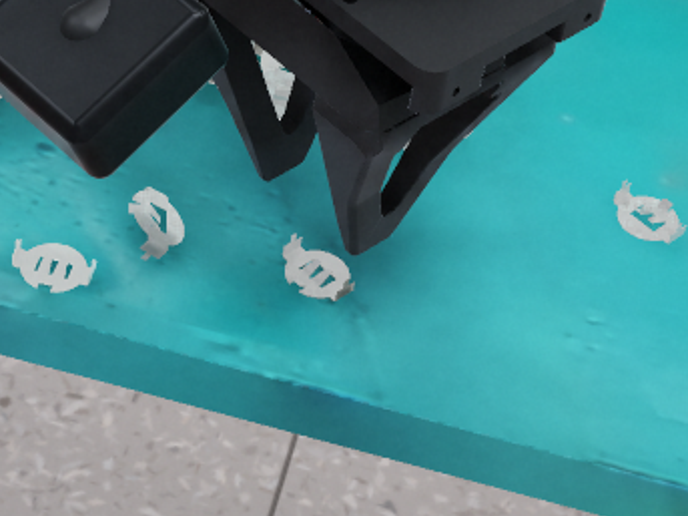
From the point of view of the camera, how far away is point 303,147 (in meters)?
0.696

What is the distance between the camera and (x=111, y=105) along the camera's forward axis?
1.808ft

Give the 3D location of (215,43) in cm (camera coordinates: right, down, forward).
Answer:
(-2.8, -4.7, 56.3)

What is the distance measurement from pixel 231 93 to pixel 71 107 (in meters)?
0.111

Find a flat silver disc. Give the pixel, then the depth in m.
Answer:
(337, 272), 0.706 m

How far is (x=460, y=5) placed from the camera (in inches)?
23.50

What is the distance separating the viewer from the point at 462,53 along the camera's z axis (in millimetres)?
585

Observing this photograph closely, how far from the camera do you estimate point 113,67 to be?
55.3cm

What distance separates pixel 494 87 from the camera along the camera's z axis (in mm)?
635

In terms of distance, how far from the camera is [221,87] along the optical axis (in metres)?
0.661

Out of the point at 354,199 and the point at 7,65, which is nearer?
the point at 7,65

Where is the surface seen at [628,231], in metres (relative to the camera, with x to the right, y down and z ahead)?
(0.080, -0.007, 0.732)

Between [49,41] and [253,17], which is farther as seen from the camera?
[253,17]

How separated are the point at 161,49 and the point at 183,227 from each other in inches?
6.28

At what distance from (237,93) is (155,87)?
0.334 feet

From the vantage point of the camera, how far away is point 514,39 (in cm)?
59.4
